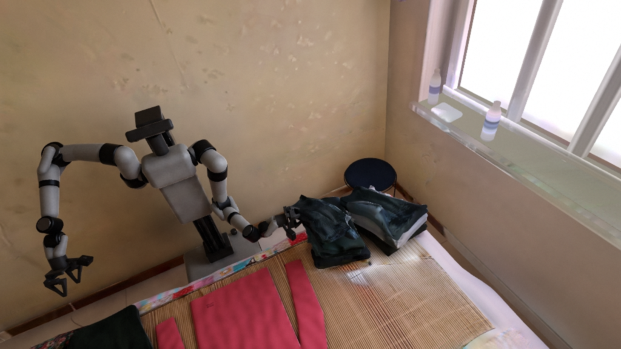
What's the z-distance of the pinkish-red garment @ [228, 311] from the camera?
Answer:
4.7 ft
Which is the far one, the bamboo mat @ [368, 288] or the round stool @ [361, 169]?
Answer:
The round stool
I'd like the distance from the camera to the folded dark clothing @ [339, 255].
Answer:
5.0 ft
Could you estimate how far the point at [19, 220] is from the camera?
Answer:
5.5 ft
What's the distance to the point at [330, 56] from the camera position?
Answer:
6.2 ft
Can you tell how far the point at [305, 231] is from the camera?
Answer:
5.7 ft
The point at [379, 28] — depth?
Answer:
6.3 ft
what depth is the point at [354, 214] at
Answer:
5.2 ft
